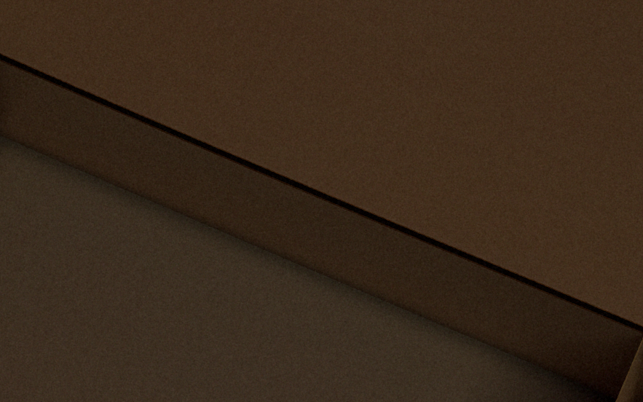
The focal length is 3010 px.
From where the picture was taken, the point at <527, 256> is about 0.652 meters away.
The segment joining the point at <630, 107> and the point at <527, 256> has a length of 0.053 meters.
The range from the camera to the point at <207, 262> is 0.699 meters.
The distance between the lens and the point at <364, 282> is 0.692 meters.
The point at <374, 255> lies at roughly 0.673 meters from the camera.
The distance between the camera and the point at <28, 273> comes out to 0.698 meters.
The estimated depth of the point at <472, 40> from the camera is 0.688 meters.
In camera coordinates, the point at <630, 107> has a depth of 0.685 meters.
